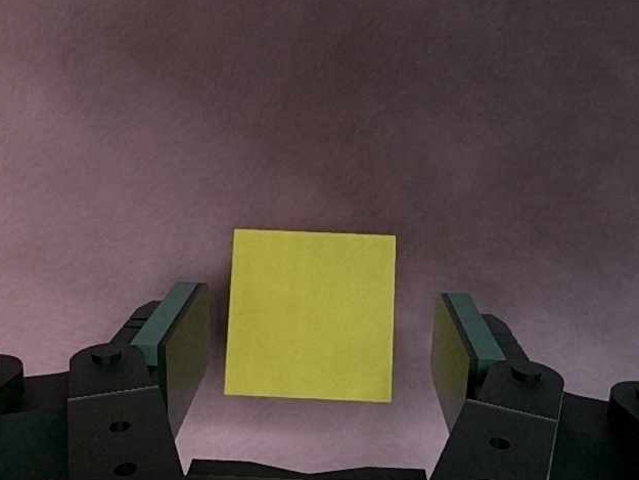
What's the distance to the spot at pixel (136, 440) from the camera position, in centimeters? 7.8cm
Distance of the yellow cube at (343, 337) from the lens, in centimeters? 13.7cm
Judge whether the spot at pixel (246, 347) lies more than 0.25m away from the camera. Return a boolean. false
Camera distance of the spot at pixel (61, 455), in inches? 4.2in
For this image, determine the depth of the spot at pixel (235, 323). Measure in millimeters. 138mm
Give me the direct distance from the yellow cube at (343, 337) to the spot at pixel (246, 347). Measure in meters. 0.020m
